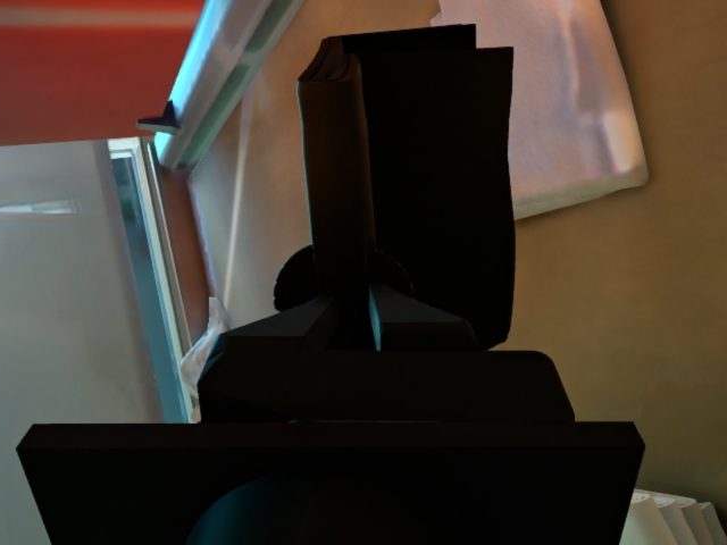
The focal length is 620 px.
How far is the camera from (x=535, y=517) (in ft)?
0.355

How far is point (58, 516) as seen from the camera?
0.110 m

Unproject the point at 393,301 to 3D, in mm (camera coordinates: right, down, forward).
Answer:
(7, 7, 154)

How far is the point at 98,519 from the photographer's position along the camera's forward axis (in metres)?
0.110

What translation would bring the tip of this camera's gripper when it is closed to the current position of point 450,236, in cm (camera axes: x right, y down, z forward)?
(4.1, -2.5, 7.4)

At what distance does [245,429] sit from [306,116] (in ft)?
0.291

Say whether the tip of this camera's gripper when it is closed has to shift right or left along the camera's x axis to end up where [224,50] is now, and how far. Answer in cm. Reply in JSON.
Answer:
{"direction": "left", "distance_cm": 18.9}

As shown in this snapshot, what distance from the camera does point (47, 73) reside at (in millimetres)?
891

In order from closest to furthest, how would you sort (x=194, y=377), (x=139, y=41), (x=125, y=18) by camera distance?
(x=125, y=18)
(x=139, y=41)
(x=194, y=377)

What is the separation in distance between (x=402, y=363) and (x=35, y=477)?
66 mm

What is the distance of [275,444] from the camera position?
0.102 m

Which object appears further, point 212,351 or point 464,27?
point 464,27

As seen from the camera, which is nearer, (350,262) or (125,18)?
(350,262)

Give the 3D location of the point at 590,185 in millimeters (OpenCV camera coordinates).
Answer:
(133, -51, 361)

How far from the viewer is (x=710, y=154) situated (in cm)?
30.0

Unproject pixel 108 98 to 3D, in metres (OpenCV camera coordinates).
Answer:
(-0.415, -0.284, 1.029)

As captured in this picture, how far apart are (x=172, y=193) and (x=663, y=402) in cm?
129.2

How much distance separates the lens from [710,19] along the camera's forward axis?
0.288 metres

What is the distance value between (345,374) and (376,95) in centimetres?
14.7

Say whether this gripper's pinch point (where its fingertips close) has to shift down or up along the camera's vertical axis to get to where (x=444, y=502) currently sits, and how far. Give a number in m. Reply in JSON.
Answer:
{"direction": "down", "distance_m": 0.030}

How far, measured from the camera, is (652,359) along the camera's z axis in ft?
1.160

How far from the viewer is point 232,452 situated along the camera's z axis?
0.335 ft

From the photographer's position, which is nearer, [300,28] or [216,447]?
[216,447]

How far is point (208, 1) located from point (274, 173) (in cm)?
24.3

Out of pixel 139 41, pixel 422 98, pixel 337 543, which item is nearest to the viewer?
pixel 337 543

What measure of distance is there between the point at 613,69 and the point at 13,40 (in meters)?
0.741

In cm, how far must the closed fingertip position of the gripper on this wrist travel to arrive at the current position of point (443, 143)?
9.4
